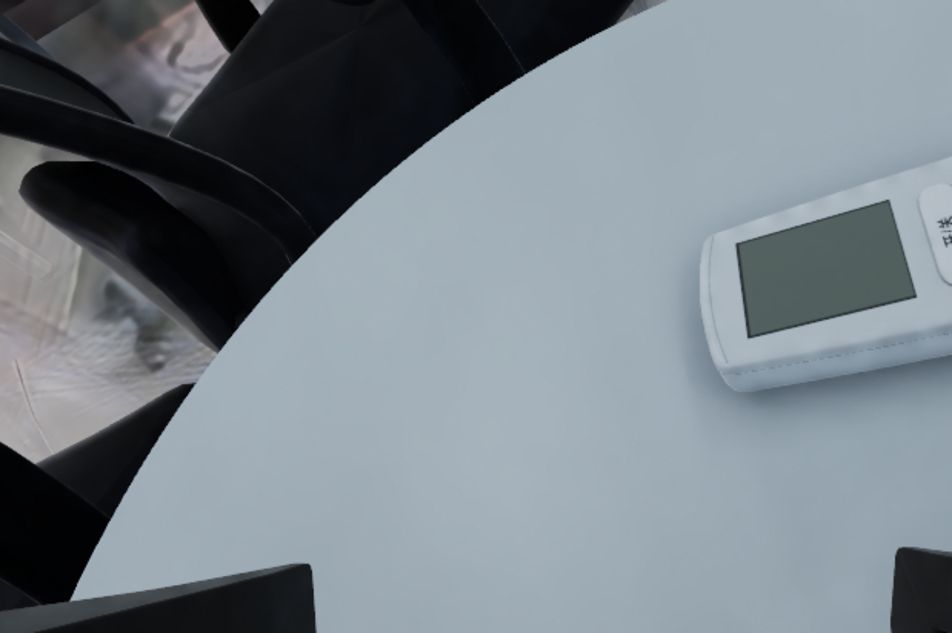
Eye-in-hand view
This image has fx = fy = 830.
Calculate the tool-frame translation, excluding approach, that aligns the gripper with the spot at (903, 214).
7.8 cm right / 5.4 cm up
Let me know the depth of the spot at (903, 214).
21.0 cm
can u tell if the spot at (900, 268) is left or right of gripper
Right
Does pointing the jaws straight at the spot at (711, 304) require an upward or a downward shift in the gripper camera image?
Up
Could you tell me how far to the left or right the spot at (711, 304) is from the fingers?
3.1 cm right
Going 4 cm along the direction the fingers point: short of the spot at (900, 268) still?
Yes
